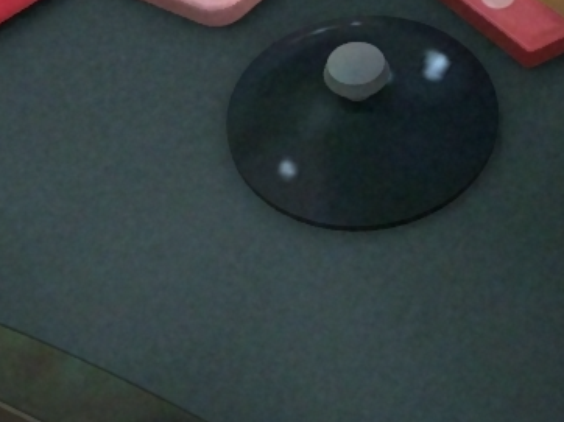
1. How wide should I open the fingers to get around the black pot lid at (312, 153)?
approx. 0.119 m
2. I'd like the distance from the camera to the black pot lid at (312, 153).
approx. 0.490 m
